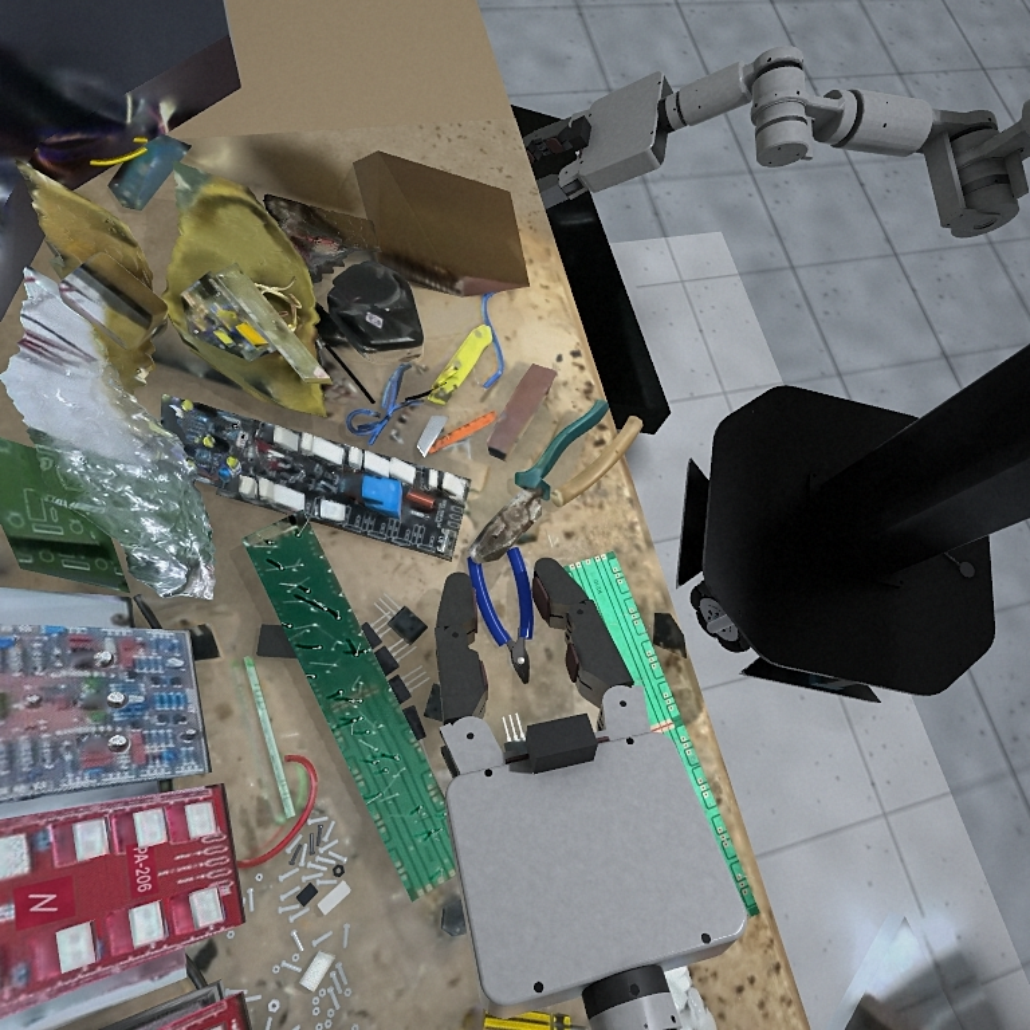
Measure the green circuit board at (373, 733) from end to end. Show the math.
True size: about 29.7 cm
Opposite edges: (275, 523), (443, 882)
Size in pixels = sqrt((443 - 275)^2 + (882 - 523)^2) = 396 px
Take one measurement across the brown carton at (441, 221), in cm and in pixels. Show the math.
True size: about 11.0 cm
Opposite edges: (421, 286), (456, 174)
Size in pixels = sqrt((456 - 421)^2 + (286 - 174)^2) = 117 px
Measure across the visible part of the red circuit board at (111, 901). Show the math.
True size: about 10.3 cm
Opposite edges: (96, 803), (123, 970)
Size in pixels = sqrt((123 - 96)^2 + (970 - 803)^2) = 169 px
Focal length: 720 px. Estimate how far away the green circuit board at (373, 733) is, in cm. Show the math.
Distance = focal length * true size / size in pixels = 720 * 29.7 / 396 = 54.0 cm
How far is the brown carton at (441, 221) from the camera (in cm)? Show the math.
Distance = focal length * true size / size in pixels = 720 * 11.0 / 117 = 67.7 cm
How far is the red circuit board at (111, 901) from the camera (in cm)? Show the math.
Distance = focal length * true size / size in pixels = 720 * 10.3 / 169 = 43.9 cm
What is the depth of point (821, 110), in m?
0.950
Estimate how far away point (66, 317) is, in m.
0.558
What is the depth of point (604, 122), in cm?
110.1
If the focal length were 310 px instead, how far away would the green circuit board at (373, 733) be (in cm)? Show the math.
Distance = focal length * true size / size in pixels = 310 * 29.7 / 396 = 23.2 cm
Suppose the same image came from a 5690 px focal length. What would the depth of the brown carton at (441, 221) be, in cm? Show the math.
Distance = focal length * true size / size in pixels = 5690 * 11.0 / 117 = 535.0 cm
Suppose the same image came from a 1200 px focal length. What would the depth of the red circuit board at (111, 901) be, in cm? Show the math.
Distance = focal length * true size / size in pixels = 1200 * 10.3 / 169 = 73.1 cm
